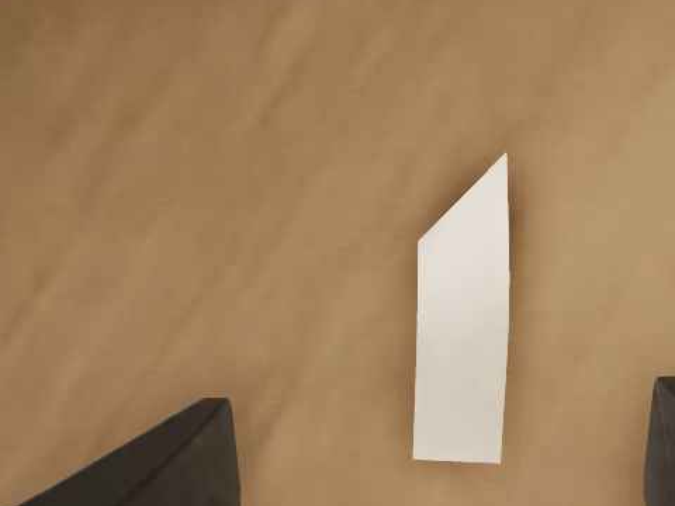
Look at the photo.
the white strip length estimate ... 3.4 cm
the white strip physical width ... 1.2 cm
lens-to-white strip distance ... 13.4 cm
